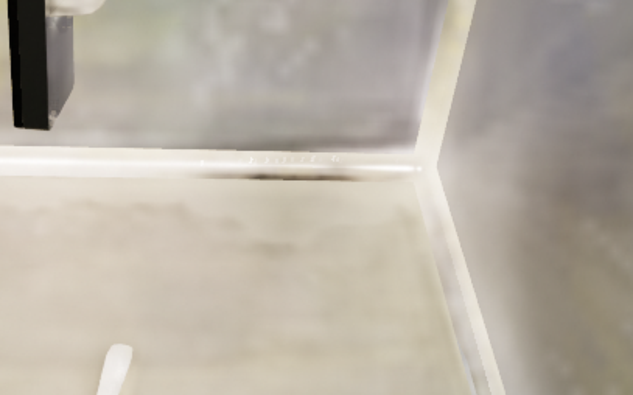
Question: What's the camera depth reading for the surface at 240,3 in inches?
Answer: Approx. 17.9 inches.

Question: If I'm looking through this camera, how far away is the surface at 602,120 in inches?
Answer: Approx. 12.9 inches.

Question: So how far away from us is the surface at 218,324 in this picture in inches?
Answer: Approx. 17.0 inches.

Question: The surface at 367,286 and the surface at 67,86: which of them is farther from the lens?
Answer: The surface at 367,286.

Question: Along the viewing direction, how far away is the surface at 386,25 in inches?
Answer: Approx. 18.4 inches.

Question: I'd like the distance from the camera to the surface at 394,86. Report lengths in inches.
Answer: Approx. 19.2 inches.

Question: Checking: how far is the surface at 240,3 from the surface at 67,86 in inches?
Answer: Approx. 8.8 inches.

